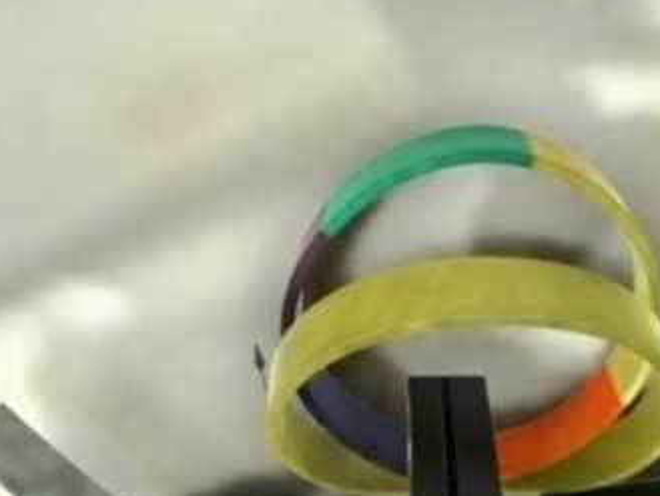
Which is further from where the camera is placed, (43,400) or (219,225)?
(43,400)

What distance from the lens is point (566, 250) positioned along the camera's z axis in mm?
106

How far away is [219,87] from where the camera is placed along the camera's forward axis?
10.2 cm

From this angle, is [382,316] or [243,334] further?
[243,334]

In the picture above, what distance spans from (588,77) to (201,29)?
0.060 m

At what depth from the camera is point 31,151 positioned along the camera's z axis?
0.364 feet

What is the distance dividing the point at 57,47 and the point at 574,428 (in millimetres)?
115

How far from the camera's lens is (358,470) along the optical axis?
4.70 inches

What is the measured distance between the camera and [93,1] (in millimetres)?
97

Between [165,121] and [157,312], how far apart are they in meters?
0.038

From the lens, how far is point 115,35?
10.0 cm

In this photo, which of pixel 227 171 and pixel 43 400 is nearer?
pixel 227 171

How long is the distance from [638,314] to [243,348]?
0.240ft

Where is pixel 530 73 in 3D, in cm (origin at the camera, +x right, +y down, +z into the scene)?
(3.0, -2.7, 9.4)

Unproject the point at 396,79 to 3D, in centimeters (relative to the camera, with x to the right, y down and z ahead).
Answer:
(1.0, -2.6, 9.7)

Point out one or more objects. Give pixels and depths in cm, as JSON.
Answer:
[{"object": "yellow wristband", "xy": [512, 278], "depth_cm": 8.3}]

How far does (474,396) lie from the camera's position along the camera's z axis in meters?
0.086

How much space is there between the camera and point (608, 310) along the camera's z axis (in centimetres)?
8.2
